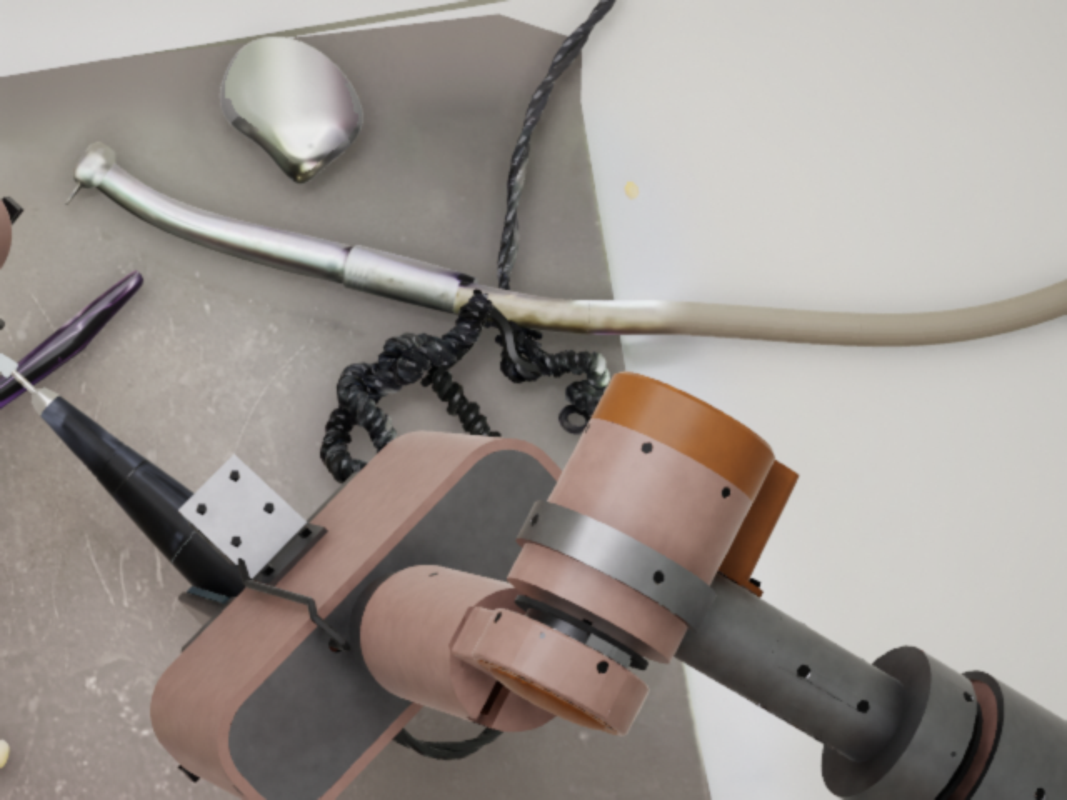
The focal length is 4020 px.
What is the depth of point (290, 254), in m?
1.536
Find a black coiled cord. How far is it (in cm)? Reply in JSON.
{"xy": [519, 339], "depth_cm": 152.7}
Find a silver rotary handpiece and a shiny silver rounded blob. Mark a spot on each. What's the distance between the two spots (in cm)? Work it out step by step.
Silver rotary handpiece: at (214, 227), depth ≈ 153.8 cm
Shiny silver rounded blob: at (295, 92), depth ≈ 154.4 cm
Difference across the image ≈ 6.1 cm
Depth difference = 154.4 − 153.8 = 0.6 cm
Distance = √(difference across the image² + depth difference²) = √(6.1² + 0.6²) = 6.1 cm
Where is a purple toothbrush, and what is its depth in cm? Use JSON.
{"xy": [50, 350], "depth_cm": 152.4}
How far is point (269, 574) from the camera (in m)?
1.337
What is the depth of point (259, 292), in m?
1.545
